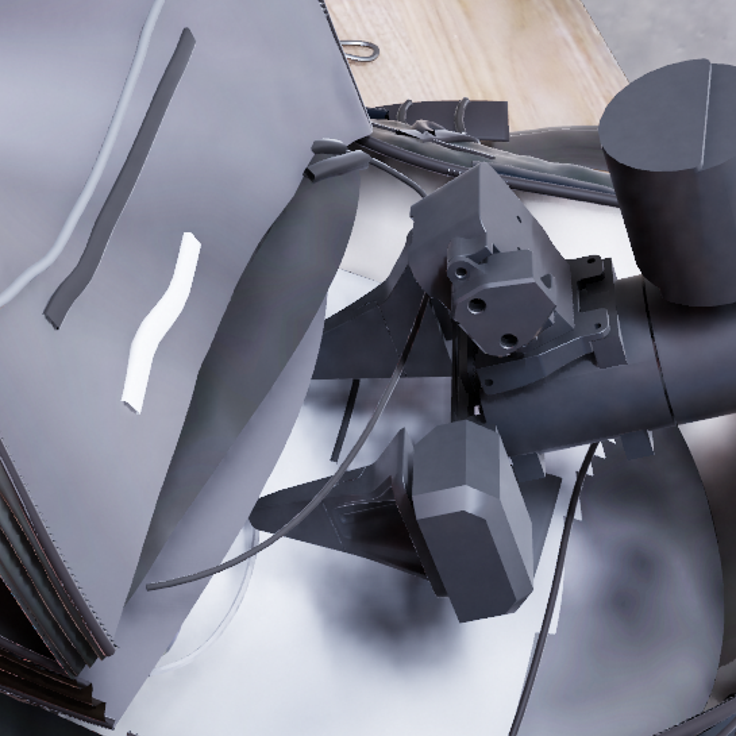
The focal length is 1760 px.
the spot at pixel (563, 79) z distance from camera (metres): 0.969
camera range to the spot at pixel (38, 378) (metres): 0.512
straight-line distance the spot at pixel (423, 636) to the spot at pixel (407, 212) (metres): 0.206
